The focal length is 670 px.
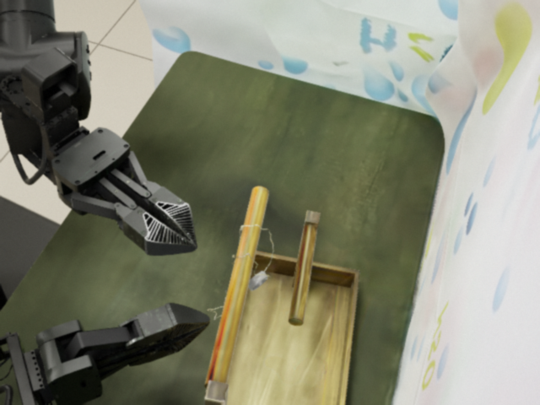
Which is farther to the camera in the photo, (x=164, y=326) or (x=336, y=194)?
(x=336, y=194)

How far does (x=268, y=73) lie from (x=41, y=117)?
0.553 m

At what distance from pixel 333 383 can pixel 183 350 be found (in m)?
0.190

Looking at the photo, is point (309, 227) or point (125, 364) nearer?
point (125, 364)

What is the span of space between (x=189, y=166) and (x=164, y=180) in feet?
0.152

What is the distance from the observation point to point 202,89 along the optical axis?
1.140m

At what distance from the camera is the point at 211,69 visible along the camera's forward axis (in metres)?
1.174

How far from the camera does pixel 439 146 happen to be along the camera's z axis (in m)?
1.100

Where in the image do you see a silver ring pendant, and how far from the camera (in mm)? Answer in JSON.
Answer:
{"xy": [262, 277], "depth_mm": 662}

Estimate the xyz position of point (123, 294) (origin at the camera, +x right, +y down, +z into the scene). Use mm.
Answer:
(-192, 121, 883)

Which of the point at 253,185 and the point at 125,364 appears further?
the point at 253,185

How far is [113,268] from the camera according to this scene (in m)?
0.907

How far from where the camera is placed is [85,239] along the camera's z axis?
36.73 inches

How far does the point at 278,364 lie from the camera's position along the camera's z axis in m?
0.834

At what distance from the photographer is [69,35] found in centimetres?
80.9

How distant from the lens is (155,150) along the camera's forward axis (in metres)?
1.046

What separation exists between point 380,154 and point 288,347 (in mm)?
377

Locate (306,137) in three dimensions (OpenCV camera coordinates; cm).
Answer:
(5.9, -10.6, 108.9)
